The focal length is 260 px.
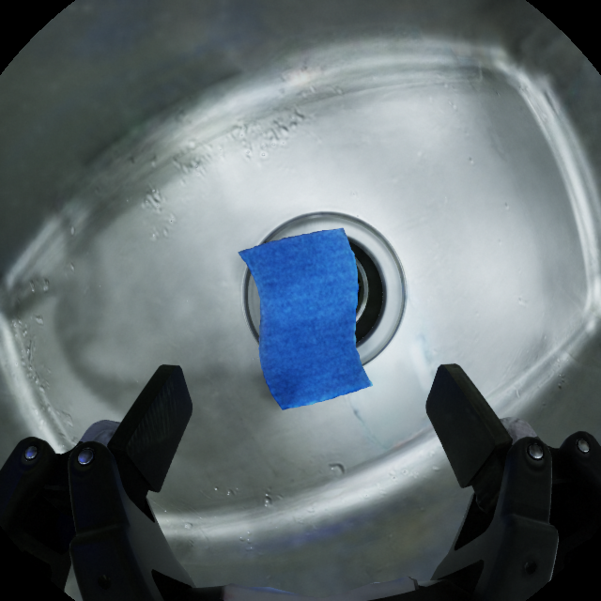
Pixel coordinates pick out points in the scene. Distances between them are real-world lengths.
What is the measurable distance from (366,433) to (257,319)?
12.6 cm

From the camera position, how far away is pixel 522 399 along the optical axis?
175 millimetres

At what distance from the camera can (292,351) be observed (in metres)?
0.163

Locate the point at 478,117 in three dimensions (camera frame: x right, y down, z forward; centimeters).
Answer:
(16.6, -17.1, 15.8)

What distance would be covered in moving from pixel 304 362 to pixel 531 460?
140 millimetres

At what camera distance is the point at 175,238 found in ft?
0.551

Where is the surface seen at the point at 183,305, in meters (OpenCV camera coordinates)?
(-0.085, 0.004, 0.176)

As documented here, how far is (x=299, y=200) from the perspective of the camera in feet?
0.564

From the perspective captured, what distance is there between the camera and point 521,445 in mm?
36

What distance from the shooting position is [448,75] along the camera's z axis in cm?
15.0

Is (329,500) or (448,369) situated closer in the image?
(448,369)

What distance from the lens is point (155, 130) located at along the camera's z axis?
0.143m

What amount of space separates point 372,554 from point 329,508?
2.41 inches

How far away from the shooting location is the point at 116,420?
181 mm

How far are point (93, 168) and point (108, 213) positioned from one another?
1.65 inches

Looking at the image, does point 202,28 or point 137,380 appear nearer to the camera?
point 202,28

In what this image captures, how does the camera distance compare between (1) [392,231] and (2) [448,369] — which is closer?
(2) [448,369]

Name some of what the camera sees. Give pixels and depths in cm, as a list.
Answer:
- blue sponge cloth [307, 296]: 16.1 cm
